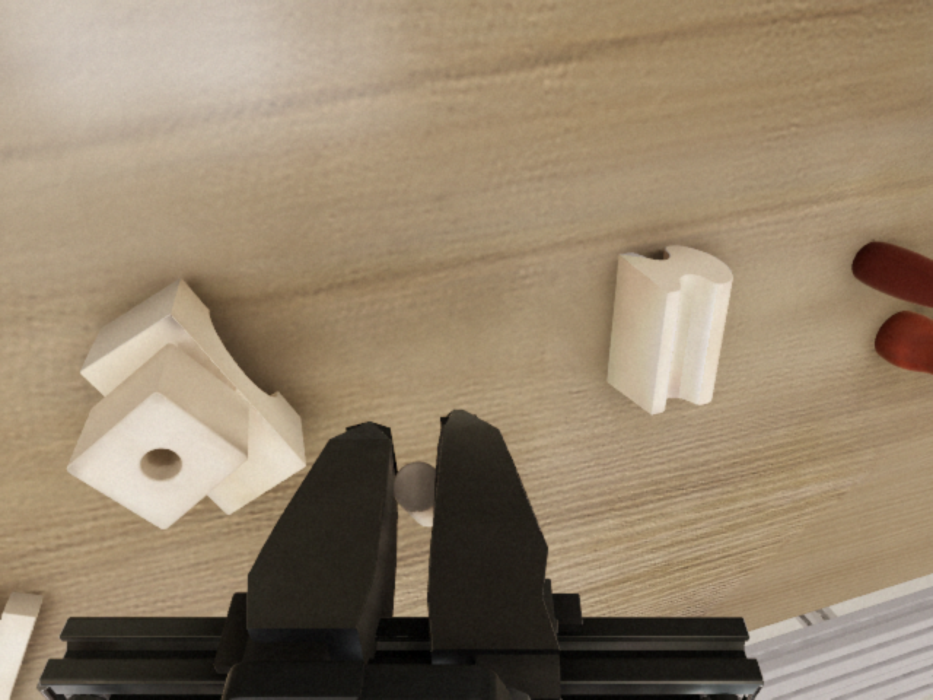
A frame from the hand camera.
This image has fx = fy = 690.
**Question:** Does a 9.1 centimeters opening suffice to grasp the grooved wooden block at [681, 347] across its width?
**Answer:** Yes

**Question:** In this picture, how far from the camera is the wooden cube at [139, 465]?
**Answer:** About 16.8 centimeters

**Question:** How far do you reckon the dark red bowling pin at [871, 264] is from the wooden cube at [139, 465]?
**Answer:** About 26.6 centimeters

**Question:** Give me the longest visible dimension of the grooved wooden block at [681, 347].
**Answer:** About 6.1 centimeters

**Question:** Checking: how far is the wooden block at [123, 356] from the grooved wooden block at [681, 347]?
**Answer:** About 17.8 centimeters

